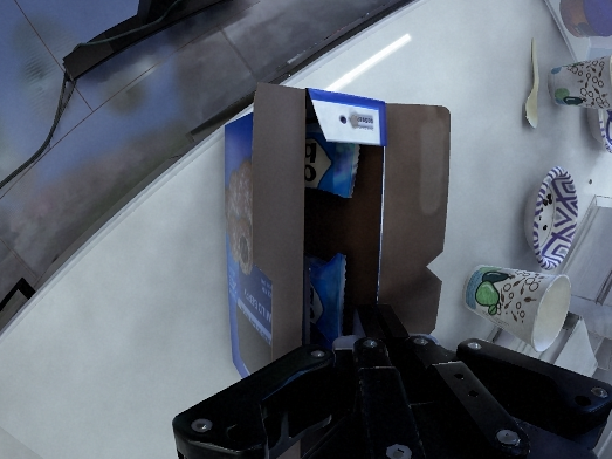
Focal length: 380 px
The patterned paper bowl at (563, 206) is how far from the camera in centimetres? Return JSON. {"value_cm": 49.3}
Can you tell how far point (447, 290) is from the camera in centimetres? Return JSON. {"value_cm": 41.1}
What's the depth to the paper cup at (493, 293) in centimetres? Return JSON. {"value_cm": 37.9}
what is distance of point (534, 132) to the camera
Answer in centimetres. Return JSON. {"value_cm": 45.5}
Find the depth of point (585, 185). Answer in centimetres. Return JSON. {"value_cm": 56.6}
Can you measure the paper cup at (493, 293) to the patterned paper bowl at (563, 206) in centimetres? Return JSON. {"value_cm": 25.0}
